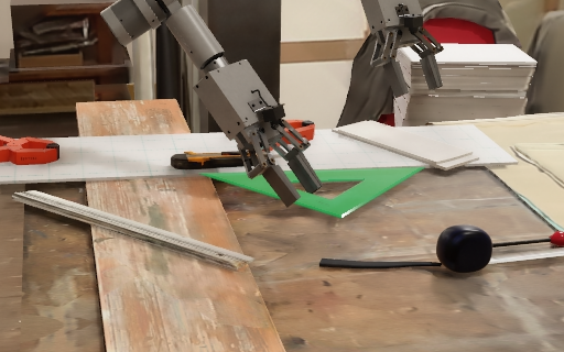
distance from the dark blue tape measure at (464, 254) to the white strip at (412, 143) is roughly 0.5 m
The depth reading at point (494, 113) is 2.5 m.
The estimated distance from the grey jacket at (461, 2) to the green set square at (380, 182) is 1.3 m.
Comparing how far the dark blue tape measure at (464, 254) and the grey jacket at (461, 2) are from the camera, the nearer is the dark blue tape measure.
